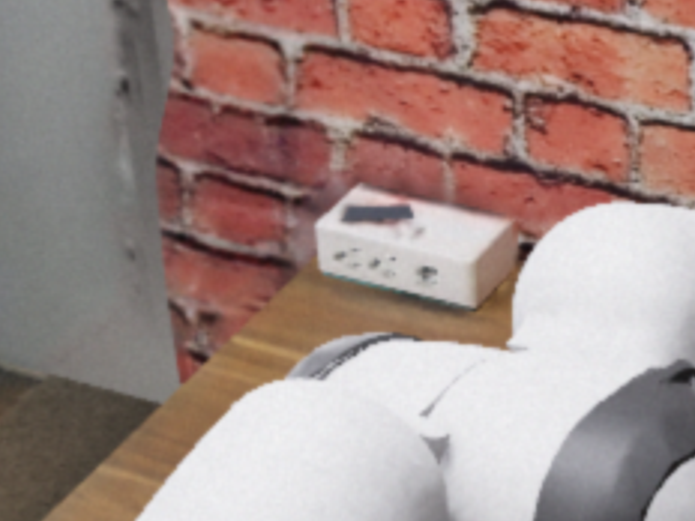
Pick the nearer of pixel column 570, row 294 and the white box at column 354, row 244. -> Pixel column 570, row 294.
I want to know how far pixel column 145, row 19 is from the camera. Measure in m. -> Roughly 2.96m.
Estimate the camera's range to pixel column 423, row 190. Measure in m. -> Roughly 1.93m.
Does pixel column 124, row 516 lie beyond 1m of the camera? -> Yes.
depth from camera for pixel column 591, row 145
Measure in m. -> Roughly 1.83m.
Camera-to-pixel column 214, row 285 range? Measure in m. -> Roughly 2.10m.
